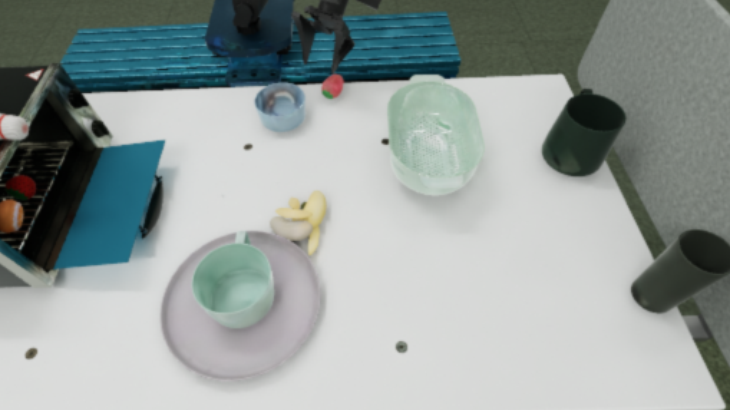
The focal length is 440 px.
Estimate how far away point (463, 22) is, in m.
2.230
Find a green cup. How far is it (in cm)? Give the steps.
Location: (231, 277)
Opposite edges: (210, 252), (262, 317)
Size in the image = √((262 − 210)² + (317 − 252)²) = 83 px
True size ≈ 13.7 cm
Depth = focal length × true size ÷ size in the image = 440 × 13.7 ÷ 83 = 72.6 cm
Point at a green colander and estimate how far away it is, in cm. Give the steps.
Location: (463, 132)
Opposite edges: (388, 137), (481, 131)
Size in the image = √((481 − 388)² + (137 − 131)²) = 93 px
True size ≈ 19.1 cm
Depth = focal length × true size ÷ size in the image = 440 × 19.1 ÷ 93 = 90.4 cm
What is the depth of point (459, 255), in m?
0.799
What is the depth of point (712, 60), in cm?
67.6
